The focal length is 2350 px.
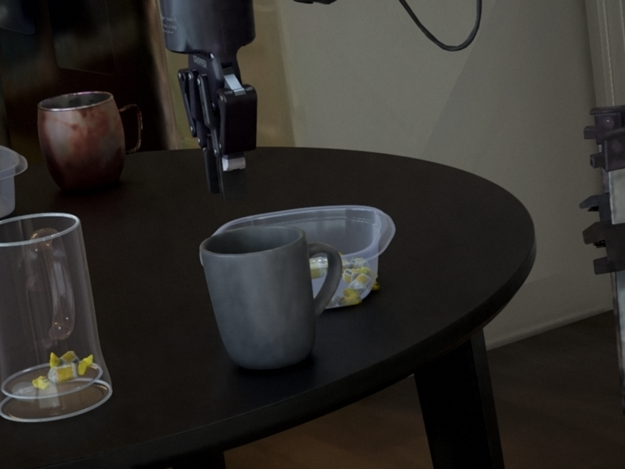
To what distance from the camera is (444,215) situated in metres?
2.35

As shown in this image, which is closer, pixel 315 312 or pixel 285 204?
pixel 315 312

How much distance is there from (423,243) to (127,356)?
358 millimetres

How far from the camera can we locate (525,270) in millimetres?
2161

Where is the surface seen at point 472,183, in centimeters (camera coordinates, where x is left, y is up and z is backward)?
(-16.7, 5.3, -245.5)

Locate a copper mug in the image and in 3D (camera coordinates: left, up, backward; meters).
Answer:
(86, 130), at (0.252, 0.115, -2.617)

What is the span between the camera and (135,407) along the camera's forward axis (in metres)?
1.91

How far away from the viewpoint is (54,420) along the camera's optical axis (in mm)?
1909

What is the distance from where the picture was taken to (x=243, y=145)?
1.88 m

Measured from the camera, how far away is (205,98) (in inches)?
74.52

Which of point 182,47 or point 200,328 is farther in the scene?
point 200,328

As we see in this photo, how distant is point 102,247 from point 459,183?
37.9 cm

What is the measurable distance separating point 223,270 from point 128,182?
760 millimetres

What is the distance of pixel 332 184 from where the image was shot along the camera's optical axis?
8.310ft

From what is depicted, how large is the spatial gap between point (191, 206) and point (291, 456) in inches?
55.36

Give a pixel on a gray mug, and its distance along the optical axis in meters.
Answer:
[276, 274], 1.922 meters

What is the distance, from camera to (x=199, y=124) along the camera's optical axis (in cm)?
193.3

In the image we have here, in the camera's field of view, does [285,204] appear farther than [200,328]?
Yes

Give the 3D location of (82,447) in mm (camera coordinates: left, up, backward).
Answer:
(180, -166, -1838)
